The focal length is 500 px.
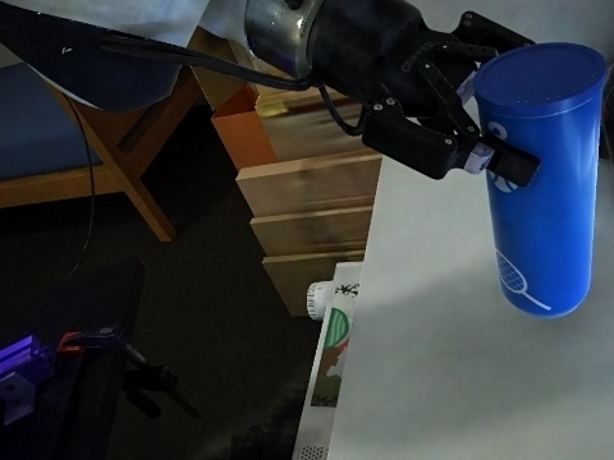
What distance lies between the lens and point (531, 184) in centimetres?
30.3

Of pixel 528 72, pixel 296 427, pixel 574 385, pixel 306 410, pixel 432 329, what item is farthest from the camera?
pixel 296 427

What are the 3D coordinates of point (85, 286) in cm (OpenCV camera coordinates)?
(-33.5, 8.6, 77.7)

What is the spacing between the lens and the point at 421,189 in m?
0.63

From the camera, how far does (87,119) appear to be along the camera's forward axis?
176.9cm

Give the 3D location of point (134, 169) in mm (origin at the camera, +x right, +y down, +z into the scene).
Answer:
(-673, -239, 2001)

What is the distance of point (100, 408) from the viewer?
59.0 cm

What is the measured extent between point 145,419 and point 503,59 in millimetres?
1493

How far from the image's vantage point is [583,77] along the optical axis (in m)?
0.27

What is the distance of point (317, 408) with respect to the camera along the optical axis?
64.0 cm

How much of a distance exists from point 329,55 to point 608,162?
0.40 metres

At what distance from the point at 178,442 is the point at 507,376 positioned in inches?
47.87

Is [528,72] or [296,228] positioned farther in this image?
[296,228]

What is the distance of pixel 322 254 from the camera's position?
138.4 cm

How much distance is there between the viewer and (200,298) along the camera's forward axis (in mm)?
1814

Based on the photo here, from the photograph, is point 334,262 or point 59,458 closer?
point 59,458

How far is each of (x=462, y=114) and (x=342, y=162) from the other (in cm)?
92.3

